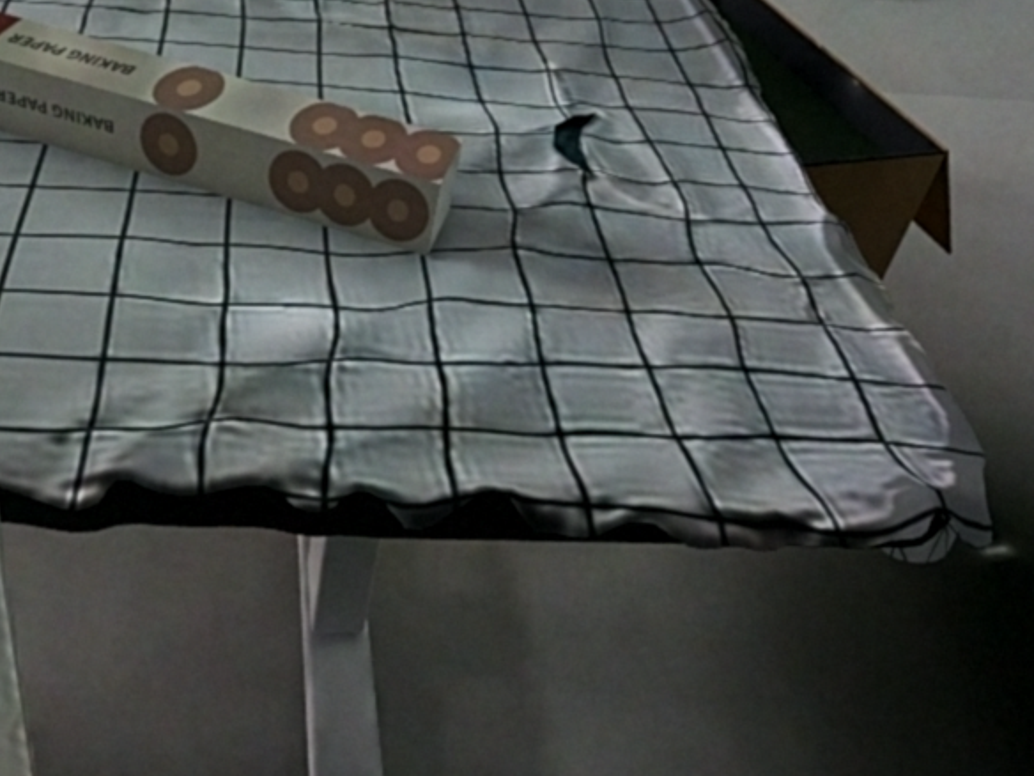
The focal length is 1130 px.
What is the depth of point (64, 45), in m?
0.567
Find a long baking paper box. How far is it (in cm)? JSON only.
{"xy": [317, 155], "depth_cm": 52.1}
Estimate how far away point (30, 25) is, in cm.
57.8
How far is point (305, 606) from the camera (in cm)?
108.0
